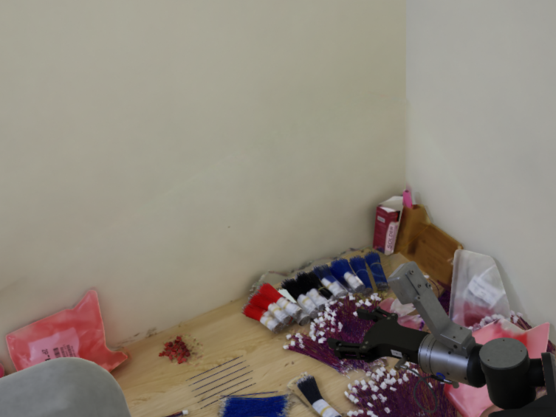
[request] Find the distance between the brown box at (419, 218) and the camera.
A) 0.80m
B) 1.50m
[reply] B
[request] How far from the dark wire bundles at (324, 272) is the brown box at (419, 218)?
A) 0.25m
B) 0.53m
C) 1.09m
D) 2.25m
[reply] A
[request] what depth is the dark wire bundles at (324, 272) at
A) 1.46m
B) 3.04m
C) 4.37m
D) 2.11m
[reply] A
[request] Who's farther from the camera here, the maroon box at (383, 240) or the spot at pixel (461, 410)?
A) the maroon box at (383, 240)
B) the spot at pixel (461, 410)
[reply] A
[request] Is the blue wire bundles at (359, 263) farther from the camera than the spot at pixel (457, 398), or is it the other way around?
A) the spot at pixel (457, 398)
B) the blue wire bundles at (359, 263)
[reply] B
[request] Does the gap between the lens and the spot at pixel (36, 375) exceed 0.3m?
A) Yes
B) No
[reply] A
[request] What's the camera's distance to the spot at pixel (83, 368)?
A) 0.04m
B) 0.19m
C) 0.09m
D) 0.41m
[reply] D
